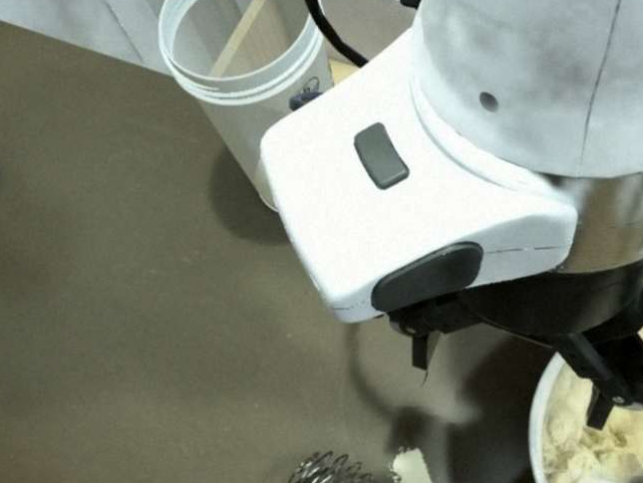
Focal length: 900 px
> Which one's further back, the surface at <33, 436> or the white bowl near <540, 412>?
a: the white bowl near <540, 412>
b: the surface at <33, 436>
b: the surface at <33, 436>
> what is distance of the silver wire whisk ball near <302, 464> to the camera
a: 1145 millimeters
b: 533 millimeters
b: 533 millimeters
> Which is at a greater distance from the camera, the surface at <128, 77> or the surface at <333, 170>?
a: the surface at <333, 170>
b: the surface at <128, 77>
b: the surface at <128, 77>
